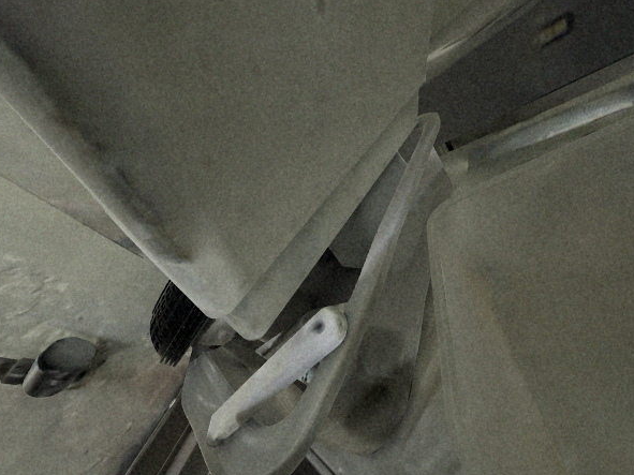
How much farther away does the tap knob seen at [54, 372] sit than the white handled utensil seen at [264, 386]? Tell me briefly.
Something like 79 mm.
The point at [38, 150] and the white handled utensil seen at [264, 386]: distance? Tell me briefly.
232 mm
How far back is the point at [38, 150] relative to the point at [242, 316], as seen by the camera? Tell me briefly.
Roughly 25 mm farther from the camera.
